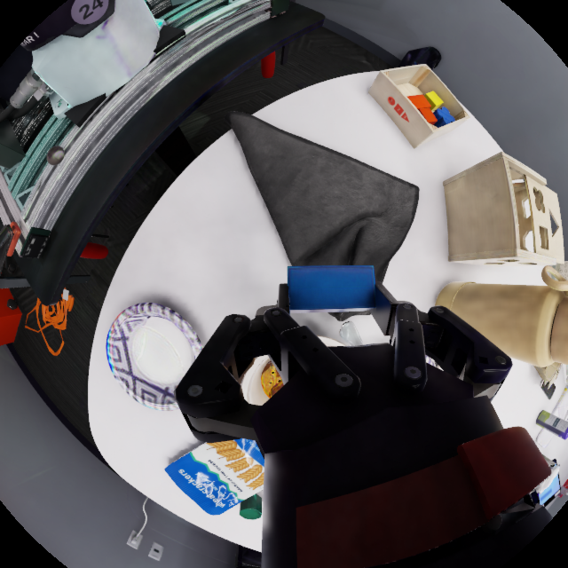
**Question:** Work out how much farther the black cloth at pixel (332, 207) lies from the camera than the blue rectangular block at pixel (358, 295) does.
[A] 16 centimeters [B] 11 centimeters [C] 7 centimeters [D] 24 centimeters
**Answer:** A

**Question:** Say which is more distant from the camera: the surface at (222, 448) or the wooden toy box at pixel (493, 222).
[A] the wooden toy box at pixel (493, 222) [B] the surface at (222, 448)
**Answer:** B

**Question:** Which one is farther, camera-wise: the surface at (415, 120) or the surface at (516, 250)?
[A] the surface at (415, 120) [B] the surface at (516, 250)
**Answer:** A

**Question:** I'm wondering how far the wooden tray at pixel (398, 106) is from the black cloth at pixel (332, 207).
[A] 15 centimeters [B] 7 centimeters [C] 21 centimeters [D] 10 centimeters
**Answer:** C

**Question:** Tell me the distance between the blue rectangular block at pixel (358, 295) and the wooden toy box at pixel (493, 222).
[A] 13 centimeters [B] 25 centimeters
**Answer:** B

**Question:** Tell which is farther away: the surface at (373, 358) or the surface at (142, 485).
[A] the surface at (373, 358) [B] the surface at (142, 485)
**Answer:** B

